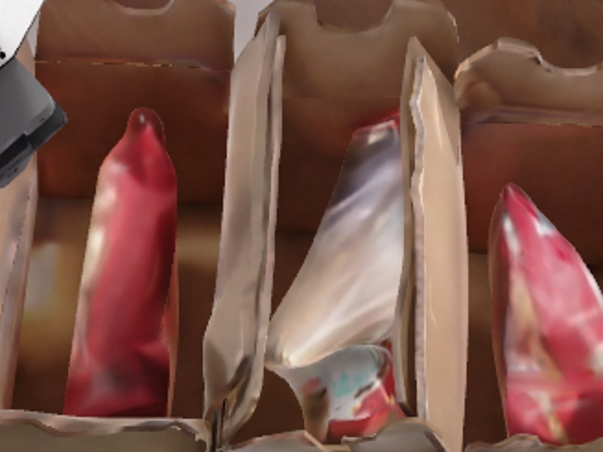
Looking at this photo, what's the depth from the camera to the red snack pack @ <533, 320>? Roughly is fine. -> Seen from the camera, the red snack pack @ <533, 320> lies at a depth of 1.8 m.
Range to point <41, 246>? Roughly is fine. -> The range from the camera to point <41, 246> is 1.9 m.
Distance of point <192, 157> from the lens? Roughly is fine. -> The camera's distance to point <192, 157> comes out to 1.9 m.
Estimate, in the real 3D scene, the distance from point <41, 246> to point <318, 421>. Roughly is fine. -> The real-world distance between point <41, 246> and point <318, 421> is approximately 0.2 m.
